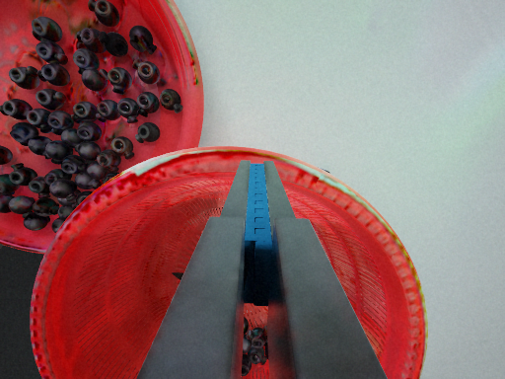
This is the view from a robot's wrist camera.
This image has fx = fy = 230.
Q: distance gripper fingertips→the spot at pixel x=128, y=181 (meters)?
A: 0.073 metres.
Q: Relative to the fingertips, is the spot at pixel x=26, y=0 or the spot at pixel x=151, y=315 nearer?
A: The spot at pixel x=151, y=315.
